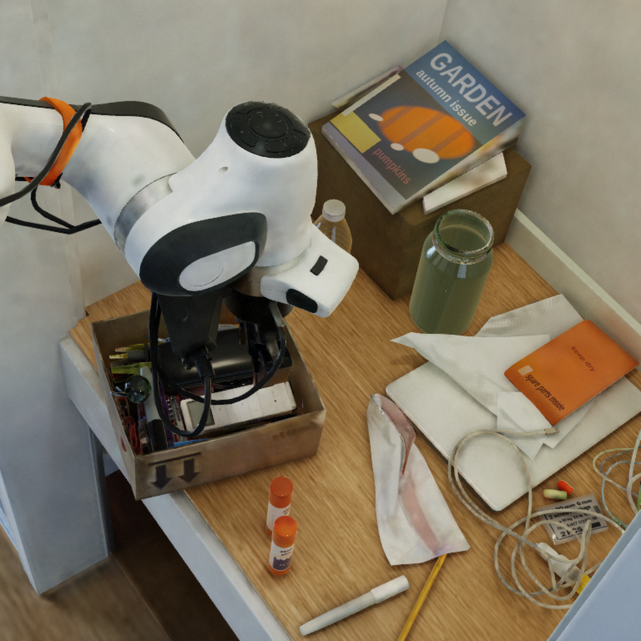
### Can you tell how far the tangled cables at column 554, row 588 is from the camera? (in centimetres) Reply in plain English.
118 cm, roughly.

### From the tangled cables at column 554, row 588, how far is the green glass jar at column 466, row 252? (in centimetres) Reply in plain English.
Somewhere around 41 cm.

### From where this photo was taken, how far away is the orange booklet at column 593, row 355? (in centimetres) Reply in plain English.
Maybe 142 cm.

### Find the distance between the spot at column 229, row 382 and the camera. (in centimetres) Reply in plain English.
About 131 cm.

### What's the distance from my viewpoint to the spot at column 219, row 252? (in centimetres) Reply in plain English.
It's about 85 cm away.

